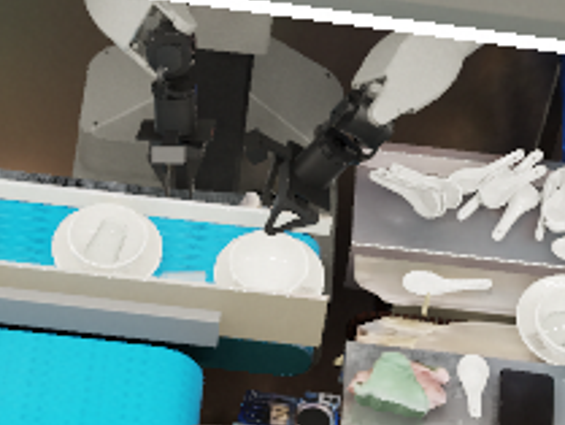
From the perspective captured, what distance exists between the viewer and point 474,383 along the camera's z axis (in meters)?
2.904

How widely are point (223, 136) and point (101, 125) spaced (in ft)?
1.099

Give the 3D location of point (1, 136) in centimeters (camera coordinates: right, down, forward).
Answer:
(-57.7, -15.5, 421.8)

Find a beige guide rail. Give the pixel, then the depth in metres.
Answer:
(285, 320), 2.863 metres

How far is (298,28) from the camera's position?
4486 millimetres

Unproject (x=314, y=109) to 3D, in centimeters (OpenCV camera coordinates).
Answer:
(6.0, -19.1, 383.9)

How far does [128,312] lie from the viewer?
283.5 centimetres

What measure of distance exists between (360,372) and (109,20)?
597 mm

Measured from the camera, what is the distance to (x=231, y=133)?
353.2 cm

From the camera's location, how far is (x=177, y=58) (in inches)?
108.54

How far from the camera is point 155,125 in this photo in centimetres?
282.9

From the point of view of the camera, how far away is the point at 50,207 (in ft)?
9.923

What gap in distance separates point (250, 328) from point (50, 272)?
293 mm

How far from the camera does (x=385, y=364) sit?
9.437 feet
